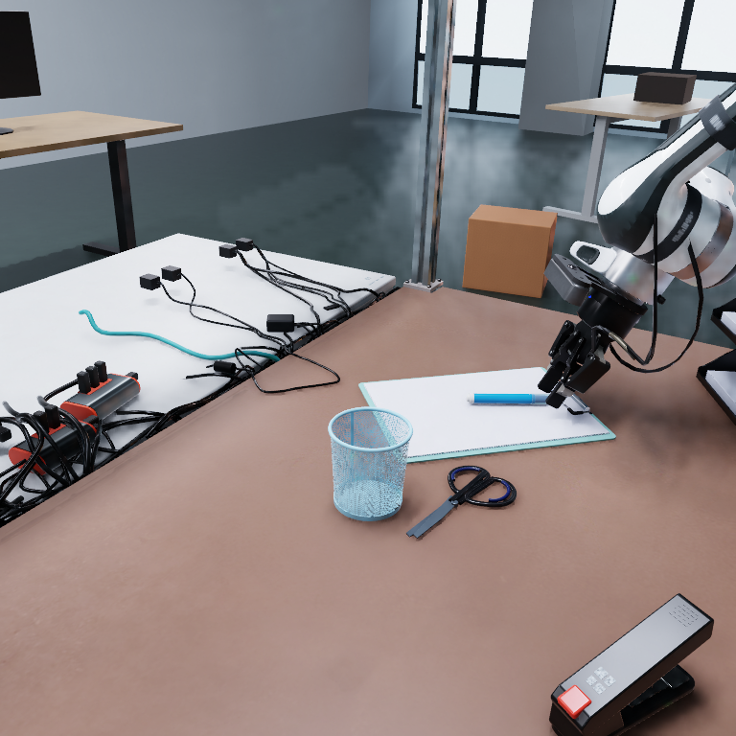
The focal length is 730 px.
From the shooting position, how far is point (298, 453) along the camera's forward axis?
0.95m

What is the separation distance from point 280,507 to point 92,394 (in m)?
0.36

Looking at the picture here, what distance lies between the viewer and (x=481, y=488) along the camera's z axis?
0.88m

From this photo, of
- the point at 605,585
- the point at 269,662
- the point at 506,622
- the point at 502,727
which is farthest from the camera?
the point at 605,585

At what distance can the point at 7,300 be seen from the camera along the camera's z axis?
1.42 metres

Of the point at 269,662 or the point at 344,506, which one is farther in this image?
the point at 344,506

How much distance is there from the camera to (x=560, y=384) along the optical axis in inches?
40.17

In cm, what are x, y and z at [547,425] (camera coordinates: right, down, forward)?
(25.1, 8.0, 102.3)

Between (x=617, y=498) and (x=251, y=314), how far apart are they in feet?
2.54

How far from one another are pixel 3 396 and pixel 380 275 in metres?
0.82

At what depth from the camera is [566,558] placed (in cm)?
78.2

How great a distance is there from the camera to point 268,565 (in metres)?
0.76

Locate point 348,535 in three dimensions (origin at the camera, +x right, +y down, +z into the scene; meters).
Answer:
(-0.022, 0.184, 0.804)

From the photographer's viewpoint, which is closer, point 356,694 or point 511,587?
point 356,694

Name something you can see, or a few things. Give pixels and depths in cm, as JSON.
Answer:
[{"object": "black scissors", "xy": [487, 481], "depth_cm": 89.6}, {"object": "stapler", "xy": [655, 676], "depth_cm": 58.0}, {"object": "blue marker", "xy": [522, 397], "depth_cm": 106.6}, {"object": "hub", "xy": [100, 395], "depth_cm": 102.5}, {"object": "desk cables", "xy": [287, 321], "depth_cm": 131.1}, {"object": "light blue mesh cup", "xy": [358, 504], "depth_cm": 81.5}]

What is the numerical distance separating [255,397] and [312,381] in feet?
0.32

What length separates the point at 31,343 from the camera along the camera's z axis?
48.99 inches

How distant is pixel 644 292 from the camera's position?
3.113ft
